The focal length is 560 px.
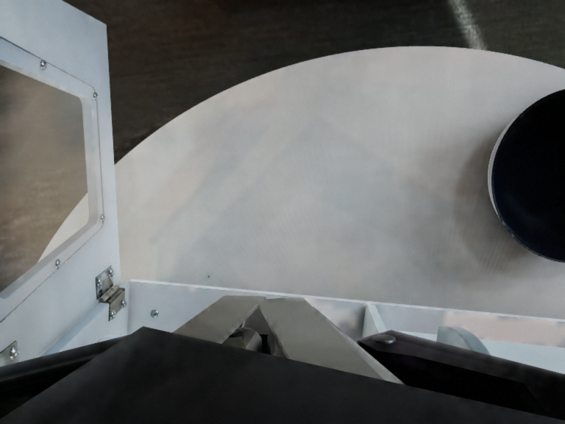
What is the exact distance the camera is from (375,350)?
4.28 inches

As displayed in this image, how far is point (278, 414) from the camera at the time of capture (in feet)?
0.084

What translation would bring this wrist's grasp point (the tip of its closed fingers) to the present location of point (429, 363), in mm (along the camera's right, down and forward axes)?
(30, -9, -63)

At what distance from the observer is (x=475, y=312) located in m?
0.569

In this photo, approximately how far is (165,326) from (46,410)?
0.568m

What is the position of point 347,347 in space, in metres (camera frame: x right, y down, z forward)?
(0.009, 0.019, 0.081)

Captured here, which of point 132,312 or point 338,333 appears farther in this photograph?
point 132,312

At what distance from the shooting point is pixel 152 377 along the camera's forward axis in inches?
1.07

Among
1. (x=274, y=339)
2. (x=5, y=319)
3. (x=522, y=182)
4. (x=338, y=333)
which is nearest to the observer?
(x=338, y=333)

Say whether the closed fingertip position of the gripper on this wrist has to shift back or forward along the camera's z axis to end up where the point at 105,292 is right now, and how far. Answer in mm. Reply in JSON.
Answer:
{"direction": "forward", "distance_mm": 361}

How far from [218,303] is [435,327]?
1.624 ft

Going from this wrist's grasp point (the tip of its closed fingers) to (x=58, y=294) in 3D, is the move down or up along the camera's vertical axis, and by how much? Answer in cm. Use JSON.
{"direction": "down", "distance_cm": 2.5}

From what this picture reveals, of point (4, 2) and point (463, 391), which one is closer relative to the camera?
point (463, 391)

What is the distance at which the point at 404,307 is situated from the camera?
56.6 cm

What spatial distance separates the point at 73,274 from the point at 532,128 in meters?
0.482

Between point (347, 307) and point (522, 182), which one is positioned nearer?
point (347, 307)

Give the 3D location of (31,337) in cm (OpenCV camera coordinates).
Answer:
(-16.8, 8.4, 37.7)

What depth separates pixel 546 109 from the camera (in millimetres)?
588

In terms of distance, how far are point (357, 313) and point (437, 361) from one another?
0.476 meters

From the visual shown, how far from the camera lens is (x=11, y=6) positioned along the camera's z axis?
1.163ft

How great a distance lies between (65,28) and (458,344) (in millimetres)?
374

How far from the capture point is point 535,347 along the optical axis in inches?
17.98

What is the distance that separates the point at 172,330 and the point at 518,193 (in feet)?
1.306

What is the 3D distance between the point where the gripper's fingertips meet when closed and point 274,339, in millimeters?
53

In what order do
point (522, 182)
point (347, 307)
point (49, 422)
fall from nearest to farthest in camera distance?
point (49, 422) → point (347, 307) → point (522, 182)

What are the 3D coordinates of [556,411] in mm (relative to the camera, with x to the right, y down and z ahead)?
(38, 27, 78)

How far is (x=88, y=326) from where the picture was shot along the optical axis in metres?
0.455
